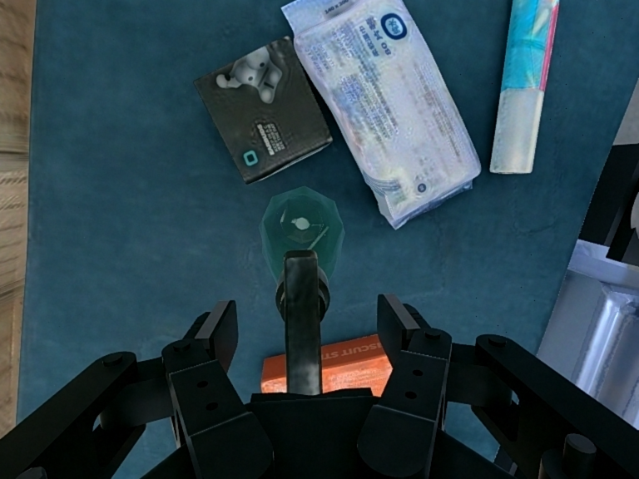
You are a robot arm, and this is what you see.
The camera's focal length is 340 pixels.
which farther the black box located at (242, 101) or pixel (284, 32): Pixel (284, 32)
pixel (571, 268) depth from viewpoint: 24 inches
the pale blue wipes pack located at (408, 126) depth value: 13 inches
pixel (150, 173) distance from viewpoint: 16 inches
point-to-point distance pixel (422, 438)–the black box located at (242, 101): 13 inches
depth to pixel (53, 185): 16 inches
